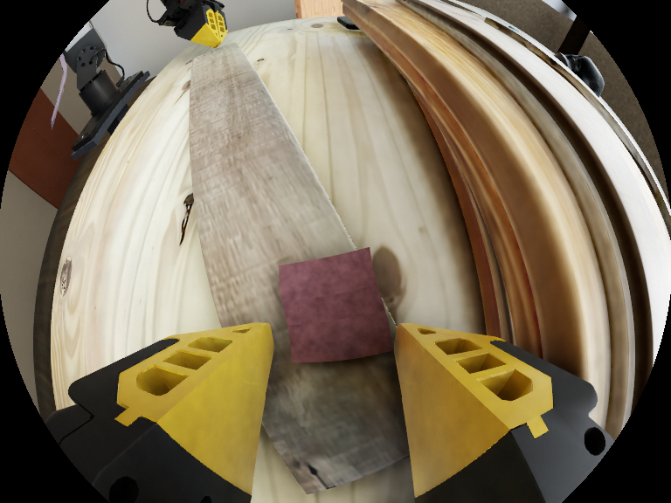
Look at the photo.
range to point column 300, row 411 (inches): 3
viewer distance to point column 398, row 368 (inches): 3
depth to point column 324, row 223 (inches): 4
